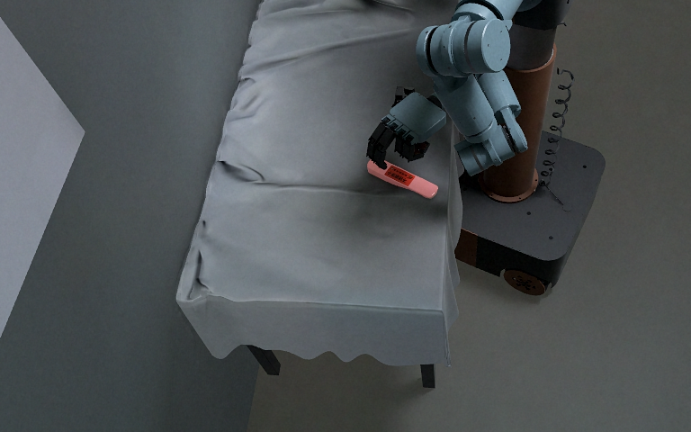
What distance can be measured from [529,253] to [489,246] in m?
0.129

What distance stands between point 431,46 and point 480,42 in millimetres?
106

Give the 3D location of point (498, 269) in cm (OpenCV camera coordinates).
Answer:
(50.8, 17.7, 217.9)

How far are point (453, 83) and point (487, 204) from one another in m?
0.897

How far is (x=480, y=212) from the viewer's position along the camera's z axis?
2108mm

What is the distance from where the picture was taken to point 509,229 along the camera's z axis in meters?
2.062

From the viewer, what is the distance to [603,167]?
7.004ft

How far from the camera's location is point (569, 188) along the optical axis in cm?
211.1

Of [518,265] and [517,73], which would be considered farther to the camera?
[518,265]

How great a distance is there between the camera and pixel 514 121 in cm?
139.0

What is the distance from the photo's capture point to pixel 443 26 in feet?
3.977

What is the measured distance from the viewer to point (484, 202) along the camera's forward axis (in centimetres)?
212.6

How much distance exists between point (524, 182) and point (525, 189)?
0.054 metres

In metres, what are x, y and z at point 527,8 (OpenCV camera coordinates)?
(0.370, -0.421, 1.336)

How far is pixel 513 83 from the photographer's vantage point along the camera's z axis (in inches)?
65.98

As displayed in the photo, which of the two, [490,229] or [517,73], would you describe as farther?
[490,229]

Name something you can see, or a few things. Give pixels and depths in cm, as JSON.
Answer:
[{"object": "pink chopstick case sleeve", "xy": [422, 187], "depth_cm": 160.7}]

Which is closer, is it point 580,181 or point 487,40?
point 487,40
